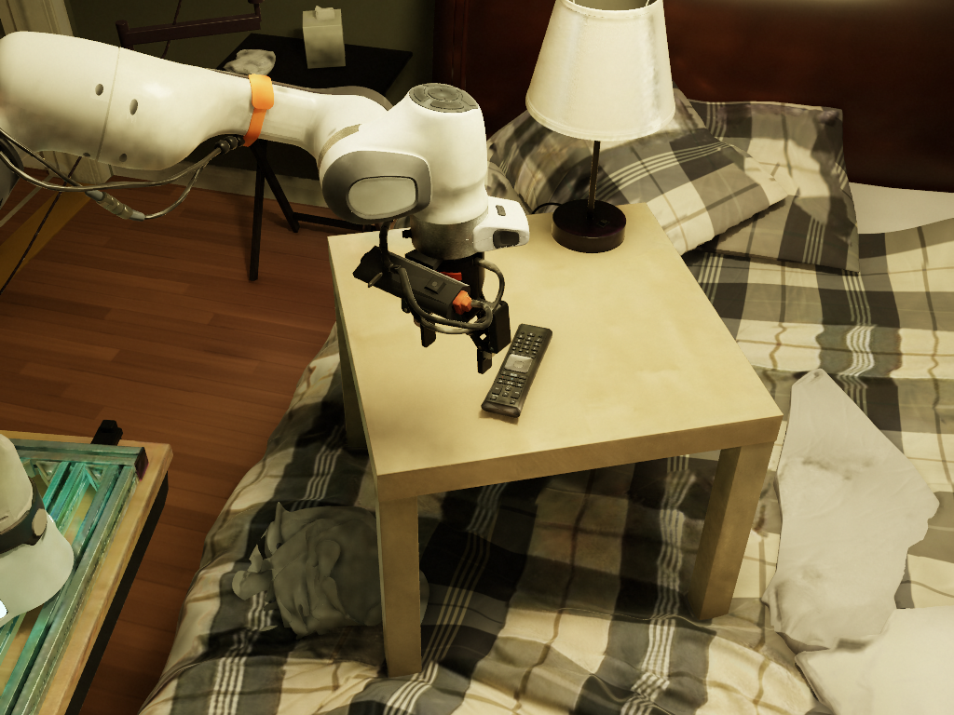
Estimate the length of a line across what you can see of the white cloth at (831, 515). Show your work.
Physical size ≈ 24.5 cm
Opposite edges: (778, 506), (925, 533)
Size in pixels = √((925 − 778)² + (533 − 506)²) = 149 px
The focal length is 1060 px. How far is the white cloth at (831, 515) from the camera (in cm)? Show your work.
Depth = focal length × physical size ÷ size in pixels = 1060 × 24.5 ÷ 149 = 174.3 cm
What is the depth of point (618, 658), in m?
1.584
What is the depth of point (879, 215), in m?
2.529
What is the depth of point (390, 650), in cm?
156.7
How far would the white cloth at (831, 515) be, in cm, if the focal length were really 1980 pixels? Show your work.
Depth = focal length × physical size ÷ size in pixels = 1980 × 24.5 ÷ 149 = 325.6 cm
